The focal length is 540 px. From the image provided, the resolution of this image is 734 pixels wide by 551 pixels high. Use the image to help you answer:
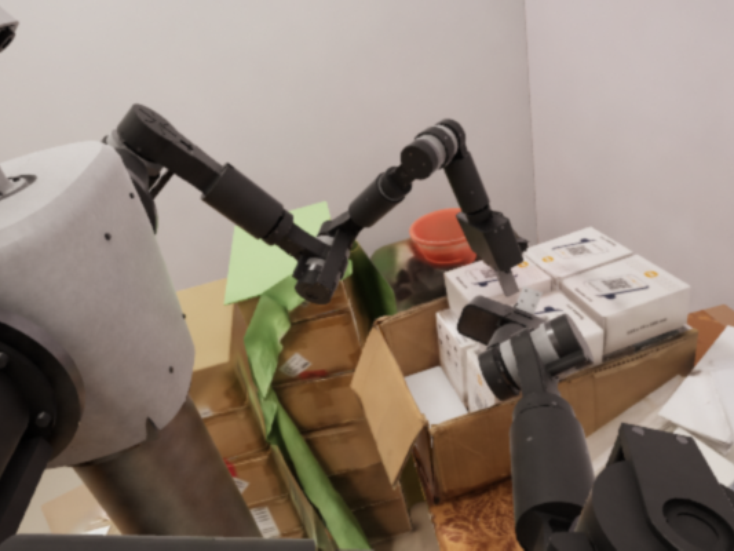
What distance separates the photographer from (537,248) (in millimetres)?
1077

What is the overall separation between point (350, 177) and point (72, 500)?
5.318 ft

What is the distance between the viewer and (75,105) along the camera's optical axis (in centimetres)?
173.4

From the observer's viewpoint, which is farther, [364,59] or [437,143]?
[364,59]

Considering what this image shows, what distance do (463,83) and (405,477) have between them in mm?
1359

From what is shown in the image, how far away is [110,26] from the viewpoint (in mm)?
1643

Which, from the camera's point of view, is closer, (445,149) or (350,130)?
(445,149)

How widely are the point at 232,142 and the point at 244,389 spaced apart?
0.91 m

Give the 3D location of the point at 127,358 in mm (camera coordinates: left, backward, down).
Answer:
(231, -511, 80)

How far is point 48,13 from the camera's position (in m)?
1.60

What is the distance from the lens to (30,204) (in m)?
0.45

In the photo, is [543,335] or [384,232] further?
[384,232]

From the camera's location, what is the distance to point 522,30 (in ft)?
6.08

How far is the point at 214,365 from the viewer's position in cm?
131.9

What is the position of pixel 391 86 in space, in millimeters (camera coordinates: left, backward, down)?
(-84, -1872, -653)

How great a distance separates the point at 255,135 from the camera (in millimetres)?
1878

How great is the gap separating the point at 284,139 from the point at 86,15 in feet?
2.32
